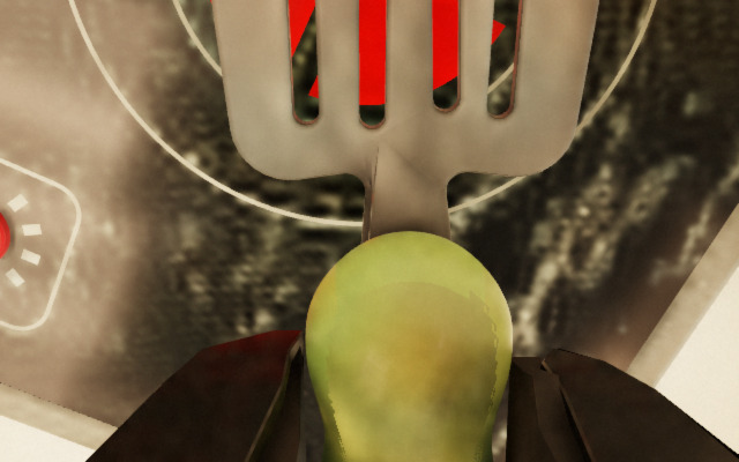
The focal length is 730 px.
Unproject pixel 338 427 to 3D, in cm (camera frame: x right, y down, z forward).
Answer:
(-0.3, 1.8, 6.5)

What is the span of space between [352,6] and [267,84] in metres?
0.011

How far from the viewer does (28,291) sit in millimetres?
126

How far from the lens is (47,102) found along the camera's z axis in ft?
0.378

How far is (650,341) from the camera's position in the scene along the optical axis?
5.15 inches

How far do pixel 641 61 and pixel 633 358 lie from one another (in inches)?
2.08

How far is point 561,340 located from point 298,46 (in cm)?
6.8

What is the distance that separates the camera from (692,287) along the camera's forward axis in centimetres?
12.7

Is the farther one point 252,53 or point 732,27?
point 732,27

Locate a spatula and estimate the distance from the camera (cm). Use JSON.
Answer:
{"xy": [409, 388], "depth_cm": 6.1}

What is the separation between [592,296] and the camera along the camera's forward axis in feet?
0.420

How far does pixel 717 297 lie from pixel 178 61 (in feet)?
0.336

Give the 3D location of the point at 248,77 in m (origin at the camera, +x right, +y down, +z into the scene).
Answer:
(-0.011, -0.014, 0.068)

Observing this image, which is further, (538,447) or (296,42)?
(296,42)

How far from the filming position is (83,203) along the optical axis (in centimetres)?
12.1

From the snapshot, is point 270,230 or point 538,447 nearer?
point 538,447

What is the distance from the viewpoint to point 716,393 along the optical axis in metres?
0.140

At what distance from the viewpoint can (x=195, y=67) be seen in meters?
0.114
